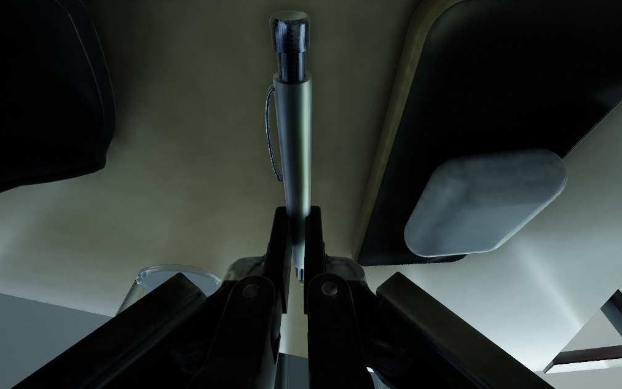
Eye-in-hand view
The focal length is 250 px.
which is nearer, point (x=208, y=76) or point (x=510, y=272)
point (x=208, y=76)
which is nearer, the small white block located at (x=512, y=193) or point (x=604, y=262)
small white block located at (x=512, y=193)
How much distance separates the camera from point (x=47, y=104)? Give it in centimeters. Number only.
7.8
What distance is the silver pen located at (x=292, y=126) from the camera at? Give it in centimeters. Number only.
6.4
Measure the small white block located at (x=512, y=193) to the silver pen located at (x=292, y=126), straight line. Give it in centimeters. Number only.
7.8
